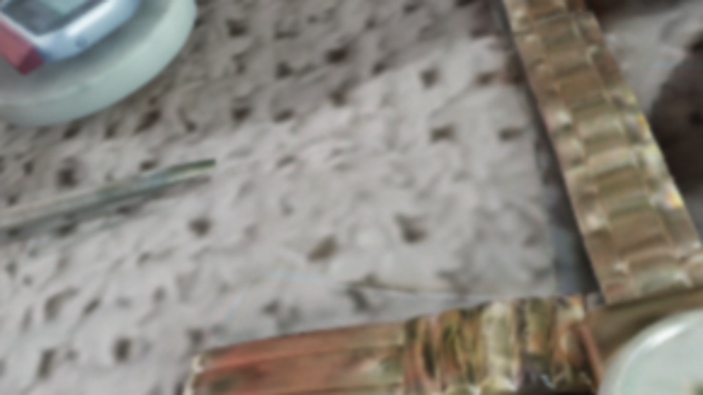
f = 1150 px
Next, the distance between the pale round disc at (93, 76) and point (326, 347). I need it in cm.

10.4 cm

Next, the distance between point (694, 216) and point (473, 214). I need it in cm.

3.6 cm

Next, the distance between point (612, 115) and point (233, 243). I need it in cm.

7.1 cm

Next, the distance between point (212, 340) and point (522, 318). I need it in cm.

5.5 cm

